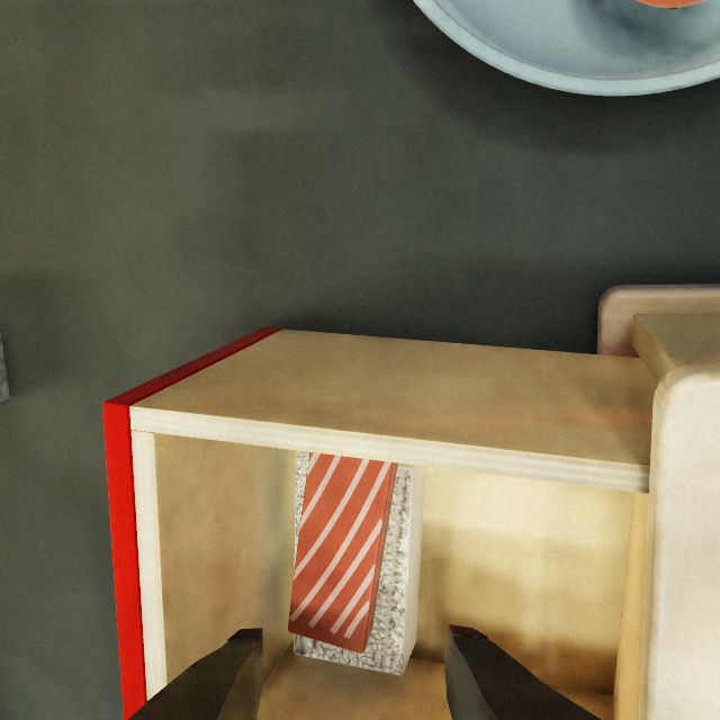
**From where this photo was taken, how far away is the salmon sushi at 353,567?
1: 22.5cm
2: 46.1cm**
1: 22.5cm

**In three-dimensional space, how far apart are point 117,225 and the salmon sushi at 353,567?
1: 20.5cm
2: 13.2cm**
2: 13.2cm

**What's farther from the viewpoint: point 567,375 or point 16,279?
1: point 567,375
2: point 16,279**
2: point 16,279

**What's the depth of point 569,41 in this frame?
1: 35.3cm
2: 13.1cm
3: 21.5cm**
3: 21.5cm

